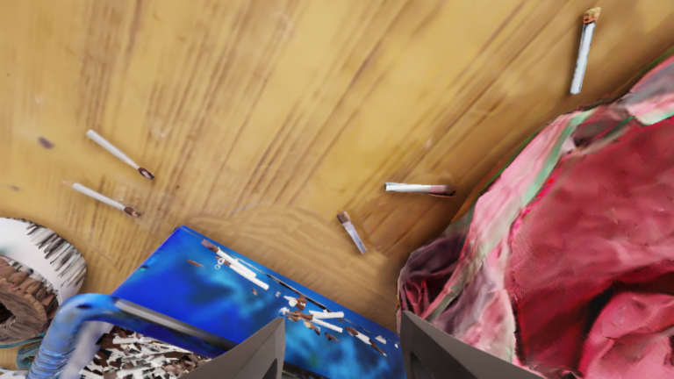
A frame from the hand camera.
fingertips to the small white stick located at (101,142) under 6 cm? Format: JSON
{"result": false}
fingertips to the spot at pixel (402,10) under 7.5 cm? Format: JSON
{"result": false}
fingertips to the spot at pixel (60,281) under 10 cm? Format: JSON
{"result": false}
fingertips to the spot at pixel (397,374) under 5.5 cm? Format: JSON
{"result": false}
